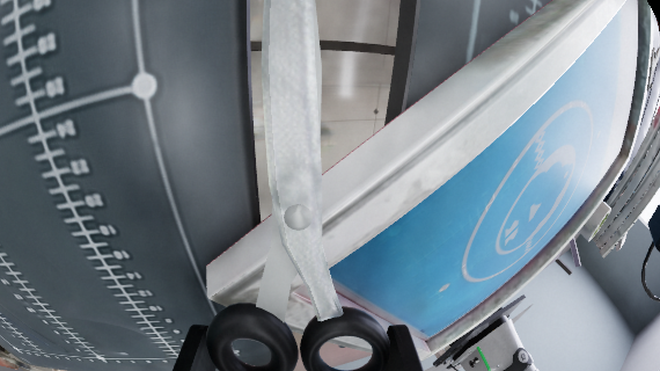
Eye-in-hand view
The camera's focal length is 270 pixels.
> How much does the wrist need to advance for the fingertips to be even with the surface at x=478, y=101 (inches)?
Around 1.6 inches forward.
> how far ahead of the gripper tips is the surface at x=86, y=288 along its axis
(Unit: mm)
36 millimetres along the approach axis.
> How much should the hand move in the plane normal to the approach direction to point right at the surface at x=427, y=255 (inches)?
It's 4.3 inches right and 1.7 inches down.
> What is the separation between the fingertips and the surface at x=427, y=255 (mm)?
I estimate 161 millimetres.
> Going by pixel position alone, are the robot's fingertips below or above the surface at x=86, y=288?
In the photo, the robot's fingertips are below the surface at x=86, y=288.
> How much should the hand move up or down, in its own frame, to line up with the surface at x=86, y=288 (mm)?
Go 27 millimetres down.
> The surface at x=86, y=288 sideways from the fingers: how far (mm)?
Around 153 millimetres left.
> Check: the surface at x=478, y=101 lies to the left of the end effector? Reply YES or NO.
NO
